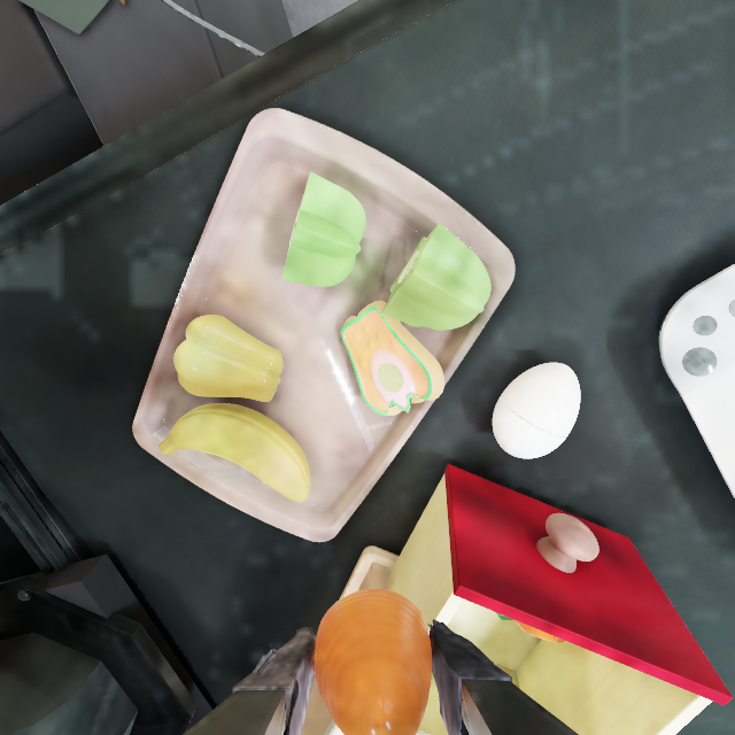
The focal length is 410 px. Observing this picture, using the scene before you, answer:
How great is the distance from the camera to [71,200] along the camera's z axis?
23.2 centimetres

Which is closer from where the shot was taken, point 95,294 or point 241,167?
point 241,167

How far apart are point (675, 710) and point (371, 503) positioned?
0.168 meters

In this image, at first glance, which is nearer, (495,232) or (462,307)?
(462,307)

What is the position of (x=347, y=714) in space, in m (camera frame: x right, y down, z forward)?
(-0.004, 0.072, 0.086)

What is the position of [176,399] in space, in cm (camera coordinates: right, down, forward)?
(-12.1, 2.0, 26.1)

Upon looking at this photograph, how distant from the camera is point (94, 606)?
28.5cm

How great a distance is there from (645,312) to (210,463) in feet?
0.873

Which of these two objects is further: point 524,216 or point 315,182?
point 524,216

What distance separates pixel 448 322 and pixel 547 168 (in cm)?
8.6

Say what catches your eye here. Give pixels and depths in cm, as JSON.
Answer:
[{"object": "orange toy food", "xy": [392, 698], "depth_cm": 8.5}, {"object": "yellow toy pepper", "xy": [203, 351], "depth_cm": 22.1}, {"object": "light green toy fruit", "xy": [319, 238], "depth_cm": 17.4}, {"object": "yellow banana", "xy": [278, 466], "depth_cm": 23.3}]

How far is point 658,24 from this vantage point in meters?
0.173

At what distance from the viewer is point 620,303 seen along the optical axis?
21.0 cm

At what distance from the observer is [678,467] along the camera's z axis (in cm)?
23.4

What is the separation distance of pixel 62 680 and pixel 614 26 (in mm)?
484

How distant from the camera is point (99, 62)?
44.1 centimetres

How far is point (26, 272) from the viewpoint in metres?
0.250

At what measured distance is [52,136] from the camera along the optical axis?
0.531 m
